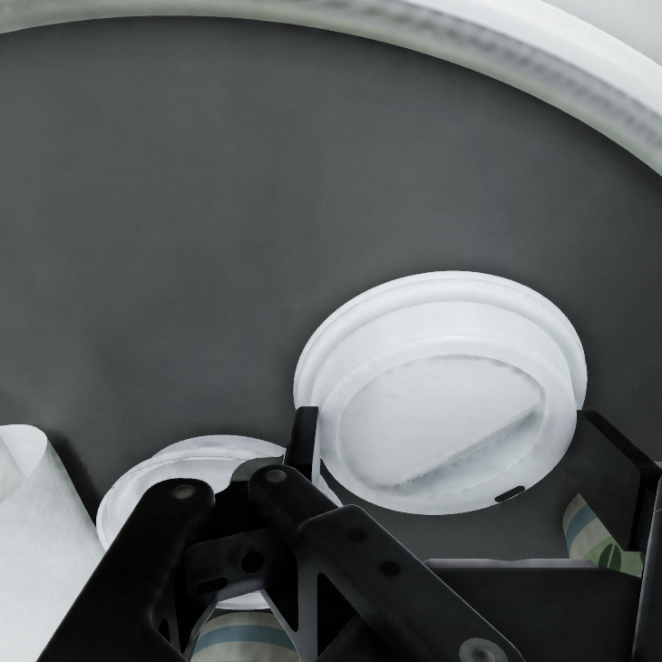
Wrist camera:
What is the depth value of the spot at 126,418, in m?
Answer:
0.180 m
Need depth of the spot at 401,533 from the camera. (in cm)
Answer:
21.4 cm
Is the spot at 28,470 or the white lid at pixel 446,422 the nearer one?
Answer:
The white lid at pixel 446,422
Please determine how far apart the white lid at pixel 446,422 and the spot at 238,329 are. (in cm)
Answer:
6.7 cm
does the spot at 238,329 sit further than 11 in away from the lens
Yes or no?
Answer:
No
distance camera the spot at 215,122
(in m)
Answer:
0.122 m
